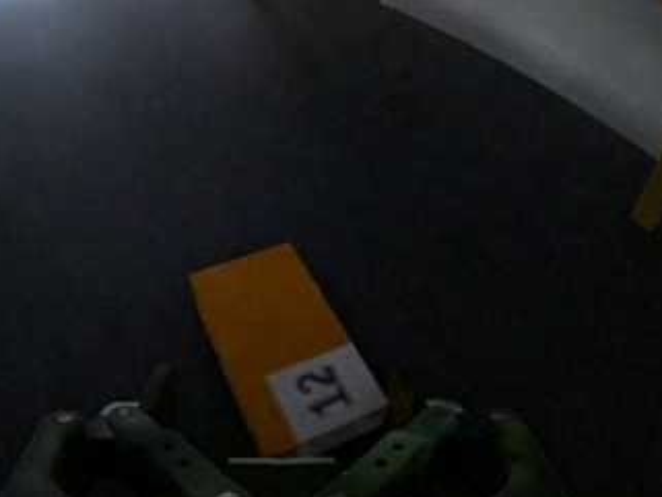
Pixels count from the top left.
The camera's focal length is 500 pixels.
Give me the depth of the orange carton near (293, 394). Its depth is about 7.4 inches.
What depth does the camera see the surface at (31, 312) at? About 9.0 inches.
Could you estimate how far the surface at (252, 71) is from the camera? Maybe 16.3 inches.
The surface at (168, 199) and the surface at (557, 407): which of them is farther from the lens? The surface at (168, 199), it's more distant.
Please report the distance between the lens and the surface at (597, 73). Approximately 19.4 inches.
